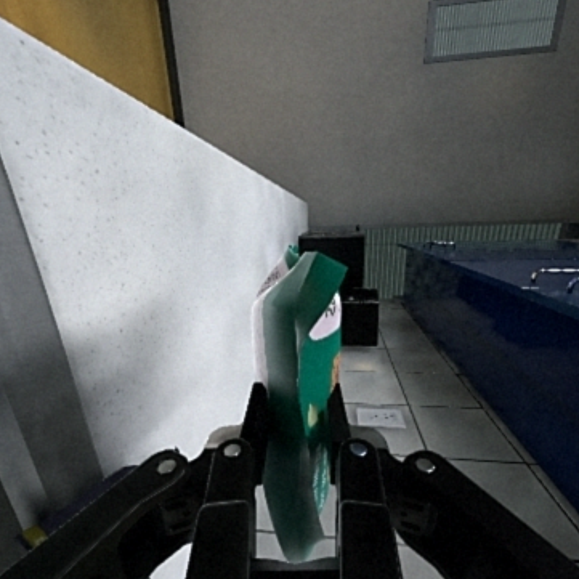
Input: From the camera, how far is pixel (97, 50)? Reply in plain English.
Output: The depth is 150.6 centimetres.
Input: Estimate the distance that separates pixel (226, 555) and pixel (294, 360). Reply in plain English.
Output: ~5.3 centimetres
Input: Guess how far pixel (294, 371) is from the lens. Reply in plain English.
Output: Around 9.6 centimetres.
